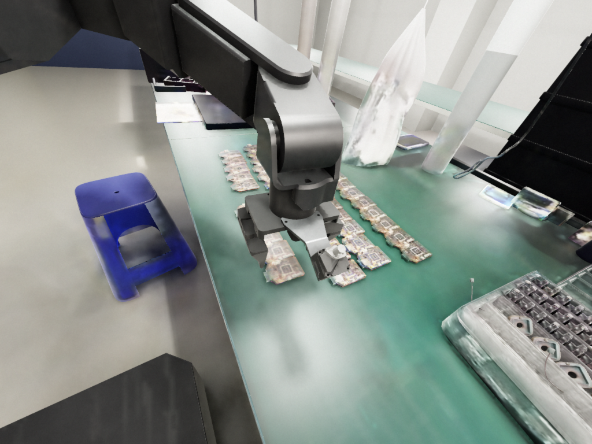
Input: What is the distance between the camera and the spot at (x=577, y=268)? Answer in a sentence.
Output: The distance between the camera and the spot at (x=577, y=268) comes out to 44.5 centimetres.
Input: How far is the blue stool @ (x=121, y=201) from me, looking through this camera? Answer in a sentence.
Output: Along the camera's viewing axis, the blue stool @ (x=121, y=201) is 86.5 centimetres out.
Input: Tell which is farther away: the white plastic bag @ (x=396, y=91) or the circuit board @ (x=274, y=269). Answer in a sentence.
Output: Of the two, the white plastic bag @ (x=396, y=91) and the circuit board @ (x=274, y=269), the farther is the white plastic bag.
Input: From the camera's point of view, is the white card @ (x=174, y=108) more than 50 centimetres away? Reply YES or NO.
Output: YES
Input: Give me the range from the camera to the white pipe post @ (x=458, y=129). Answer in a sentence.
Output: Seen from the camera, the white pipe post @ (x=458, y=129) lies at a depth of 59.5 centimetres.
